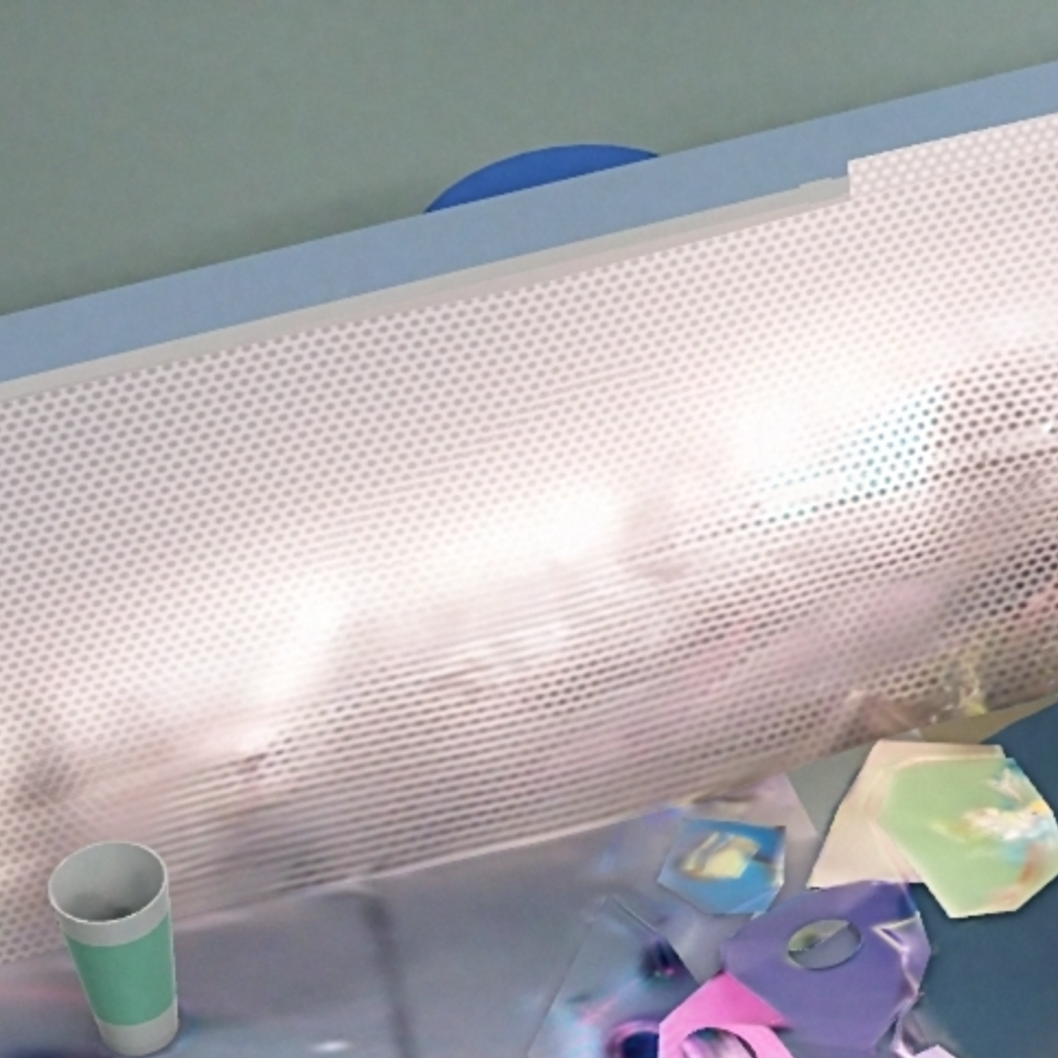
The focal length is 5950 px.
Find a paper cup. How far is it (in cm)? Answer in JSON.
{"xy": [136, 1017], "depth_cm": 433.5}
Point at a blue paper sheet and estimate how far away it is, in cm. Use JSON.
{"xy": [706, 855], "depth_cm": 448.7}
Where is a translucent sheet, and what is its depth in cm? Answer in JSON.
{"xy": [638, 986], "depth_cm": 438.9}
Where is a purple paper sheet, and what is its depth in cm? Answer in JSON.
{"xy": [840, 1026], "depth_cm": 434.7}
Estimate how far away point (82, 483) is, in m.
4.175
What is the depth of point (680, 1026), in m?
4.350
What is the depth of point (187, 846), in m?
4.434
